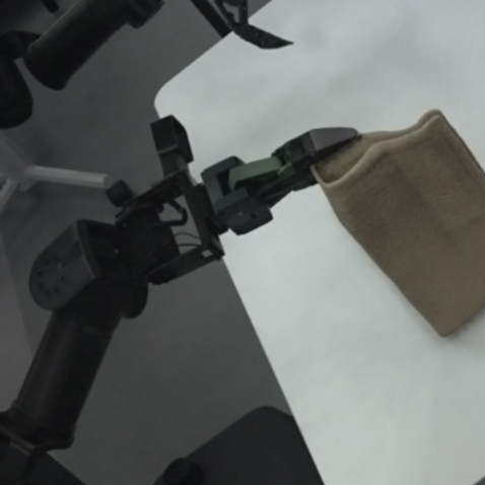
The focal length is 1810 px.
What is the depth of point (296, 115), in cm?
279.0
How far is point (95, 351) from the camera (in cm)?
205.0
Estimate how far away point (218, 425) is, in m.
3.695
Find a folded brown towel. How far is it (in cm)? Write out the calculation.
Pixel: (431, 257)
Edge pixels: (370, 258), (484, 172)
Size in pixels = √((484 - 370)² + (258 - 172)²) = 143 px
Real size ≈ 16.4 cm
Depth = focal length × real size / size in pixels = 1810 × 16.4 / 143 = 207.6 cm
